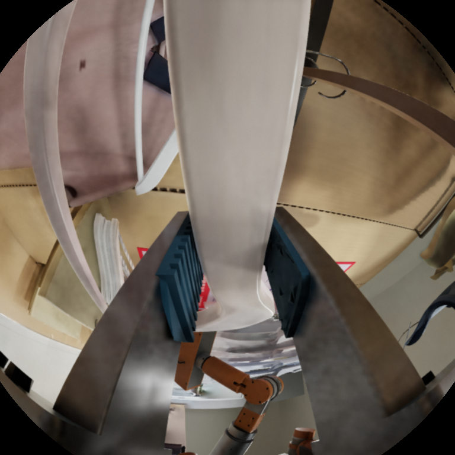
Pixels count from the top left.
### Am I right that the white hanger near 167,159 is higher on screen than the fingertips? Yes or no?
Yes.

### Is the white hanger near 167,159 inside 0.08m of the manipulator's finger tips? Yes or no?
No.

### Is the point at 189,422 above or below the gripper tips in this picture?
Below.

